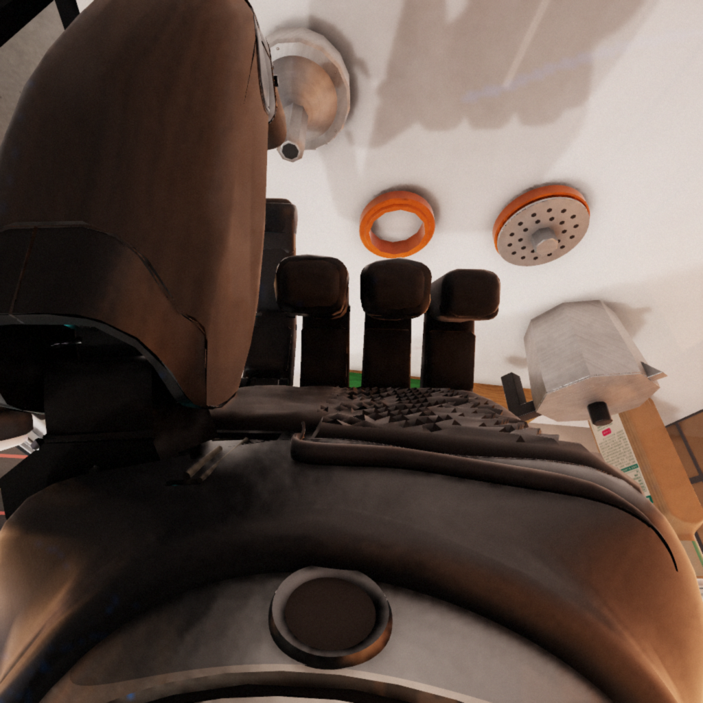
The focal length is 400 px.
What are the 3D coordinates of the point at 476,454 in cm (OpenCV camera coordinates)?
(1.8, 1.4, 5.6)

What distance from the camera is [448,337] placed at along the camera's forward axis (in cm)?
13.0

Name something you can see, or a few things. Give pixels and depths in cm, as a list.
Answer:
- large ring (554, 189): 21.6 cm
- large jug (566, 348): 28.6 cm
- large filter (519, 244): 23.9 cm

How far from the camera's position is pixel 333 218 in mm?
241

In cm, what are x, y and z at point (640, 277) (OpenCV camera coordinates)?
(20.5, -5.2, 28.3)

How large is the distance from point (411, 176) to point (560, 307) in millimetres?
166

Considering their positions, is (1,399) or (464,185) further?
(464,185)

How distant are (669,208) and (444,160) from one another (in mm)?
141

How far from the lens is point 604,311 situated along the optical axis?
0.29 metres

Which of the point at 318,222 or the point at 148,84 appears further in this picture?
the point at 318,222

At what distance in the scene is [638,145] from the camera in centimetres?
20.3

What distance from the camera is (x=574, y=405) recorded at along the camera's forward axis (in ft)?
0.97

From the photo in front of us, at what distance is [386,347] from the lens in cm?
13.2

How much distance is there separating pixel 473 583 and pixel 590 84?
22.8 centimetres

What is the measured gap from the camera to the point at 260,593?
0.076ft

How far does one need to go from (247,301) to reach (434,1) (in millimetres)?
163

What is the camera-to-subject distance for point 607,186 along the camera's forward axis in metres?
0.22

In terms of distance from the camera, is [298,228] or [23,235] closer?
[23,235]
